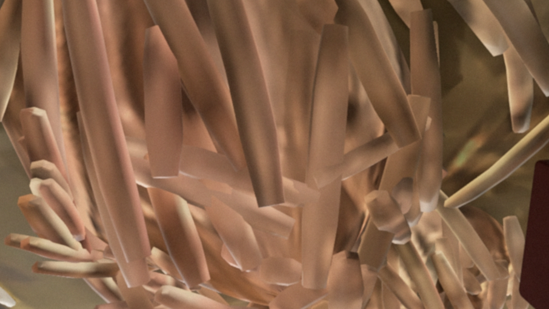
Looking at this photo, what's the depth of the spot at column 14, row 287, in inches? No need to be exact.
5 inches.

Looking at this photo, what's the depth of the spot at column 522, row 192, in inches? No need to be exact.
4 inches.

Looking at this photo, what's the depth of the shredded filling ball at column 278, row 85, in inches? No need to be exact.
2 inches.

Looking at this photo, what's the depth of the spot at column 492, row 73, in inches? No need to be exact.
3 inches.

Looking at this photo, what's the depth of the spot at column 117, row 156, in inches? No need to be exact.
2 inches.

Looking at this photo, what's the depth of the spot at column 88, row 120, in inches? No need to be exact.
2 inches.

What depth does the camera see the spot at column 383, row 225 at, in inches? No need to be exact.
2 inches.

